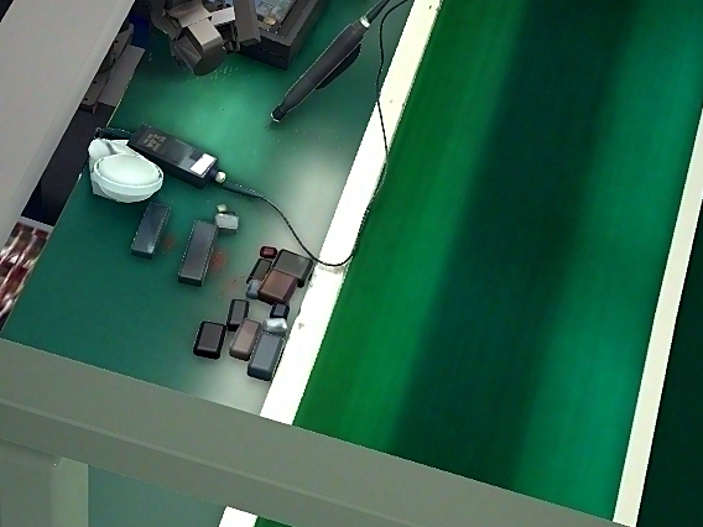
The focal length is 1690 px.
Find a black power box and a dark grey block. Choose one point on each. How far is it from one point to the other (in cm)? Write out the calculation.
Black power box: at (194, 173), depth ≈ 262.3 cm
Dark grey block: at (189, 269), depth ≈ 252.6 cm
Difference in the image plane ≈ 14.9 cm
Depth difference = 262.3 - 252.6 = 9.7 cm
Straight-line distance = √(difference in the image plane² + depth difference²) = √(14.9² + 9.7²) = 17.8 cm
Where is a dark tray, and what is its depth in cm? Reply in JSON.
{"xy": [259, 56], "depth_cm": 281.8}
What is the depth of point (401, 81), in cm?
284.2
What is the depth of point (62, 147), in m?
2.838
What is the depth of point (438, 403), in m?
2.469
